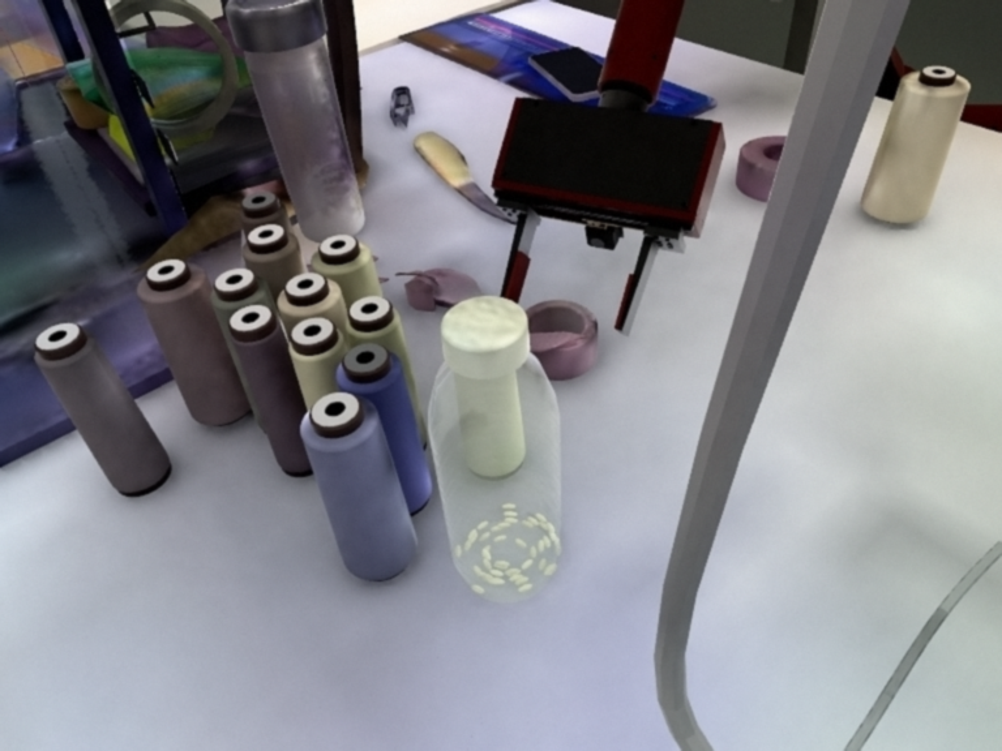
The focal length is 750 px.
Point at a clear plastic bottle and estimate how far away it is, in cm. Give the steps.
Location: (502, 561)
Edge pixels: (438, 486), (560, 473)
Size in pixels = √((560 − 438)² + (486 − 473)²) = 123 px
Physical size ≈ 6.2 cm
Depth = focal length × physical size / size in pixels = 750 × 6.2 / 123 = 37.8 cm
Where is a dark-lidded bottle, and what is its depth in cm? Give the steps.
Location: (332, 183)
Edge pixels: (274, 149), (345, 133)
Size in pixels = √((345 − 274)² + (149 − 133)²) = 73 px
Physical size ≈ 6.4 cm
Depth = focal length × physical size / size in pixels = 750 × 6.4 / 73 = 65.8 cm
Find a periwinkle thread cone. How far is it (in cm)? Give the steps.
Location: (372, 522)
Edge pixels: (322, 498), (396, 474)
Size in pixels = √((396 − 322)² + (498 − 474)²) = 78 px
Physical size ≈ 4.1 cm
Depth = focal length × physical size / size in pixels = 750 × 4.1 / 78 = 39.4 cm
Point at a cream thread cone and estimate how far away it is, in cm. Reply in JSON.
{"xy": [923, 93], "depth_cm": 59.9}
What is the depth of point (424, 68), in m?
1.041
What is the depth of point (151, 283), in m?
0.470
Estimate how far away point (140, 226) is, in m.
0.748
